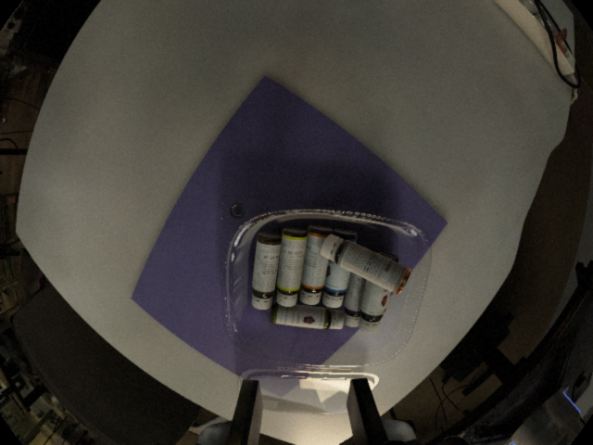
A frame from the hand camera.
Q: What forward advance puts the fingertips level with the white bottle at column 307, row 319? I need it in metres. Reply in plain English.
A: The approach depth from the fingertips to the white bottle at column 307, row 319 is about 0.137 m.
Q: Approach-axis distance from fingertips to the small white oil bottle at column 394, row 276, please. I need it in metres. Reply in plain English.
A: Ignoring sideways offset, the small white oil bottle at column 394, row 276 is ahead of the fingertips along the gripper's axis by 0.086 m.
Q: Give me the side offset to the white bottle at column 307, row 319, measured from the fingertips. I need it in metres. Reply in plain English.
A: Measured left/right from the fingertips, the white bottle at column 307, row 319 sits 0.007 m to the right.
Q: To grab the small white oil bottle at column 394, row 276, do I steer left or right? Reply in plain English.
A: To line up with the small white oil bottle at column 394, row 276, the gripper must shift right.
Q: Need the vertical delta between the gripper's pointing axis and the small white oil bottle at column 394, row 276 in gripper coordinates. I need it in metres. Reply in plain English.
A: The TCP, moving up or down in the tool frame to center on the small white oil bottle at column 394, row 276, needs to go 0.025 m up.
